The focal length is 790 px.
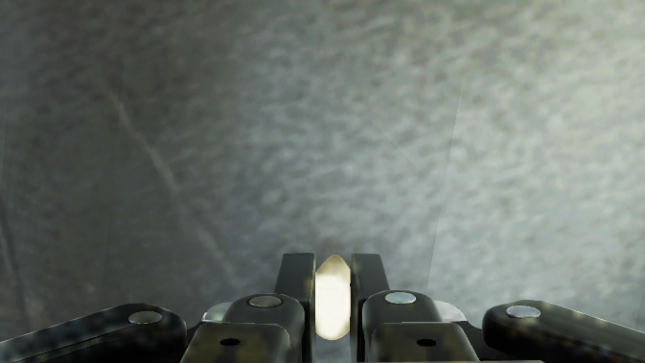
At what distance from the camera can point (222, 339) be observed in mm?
97

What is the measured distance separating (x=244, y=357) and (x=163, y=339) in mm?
30

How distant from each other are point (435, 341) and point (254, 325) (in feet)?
0.077

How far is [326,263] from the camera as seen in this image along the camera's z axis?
169mm

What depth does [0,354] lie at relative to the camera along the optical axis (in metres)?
0.106

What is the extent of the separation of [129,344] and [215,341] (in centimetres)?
2.3

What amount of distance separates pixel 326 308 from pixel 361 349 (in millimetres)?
34

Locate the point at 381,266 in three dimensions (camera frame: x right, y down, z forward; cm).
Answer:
(1.2, 1.7, 15.7)

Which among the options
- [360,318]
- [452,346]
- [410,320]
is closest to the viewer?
[452,346]

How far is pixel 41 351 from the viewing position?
10.8cm

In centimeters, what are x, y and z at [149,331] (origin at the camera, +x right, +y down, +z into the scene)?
(-2.5, 2.2, 11.7)

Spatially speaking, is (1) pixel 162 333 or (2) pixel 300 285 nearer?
(1) pixel 162 333

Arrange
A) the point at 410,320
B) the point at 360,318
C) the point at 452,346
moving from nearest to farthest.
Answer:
1. the point at 452,346
2. the point at 410,320
3. the point at 360,318

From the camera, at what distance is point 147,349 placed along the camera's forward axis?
0.116 meters

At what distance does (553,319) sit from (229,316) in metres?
0.048

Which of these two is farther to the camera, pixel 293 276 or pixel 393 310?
pixel 293 276

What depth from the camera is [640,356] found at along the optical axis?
0.102m

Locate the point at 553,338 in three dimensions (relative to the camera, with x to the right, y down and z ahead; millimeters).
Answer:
(32, 22, 111)

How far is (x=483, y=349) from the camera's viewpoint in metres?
0.121

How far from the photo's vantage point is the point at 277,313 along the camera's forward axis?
121 millimetres

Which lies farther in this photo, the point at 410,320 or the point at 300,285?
the point at 300,285

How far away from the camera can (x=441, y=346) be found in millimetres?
95
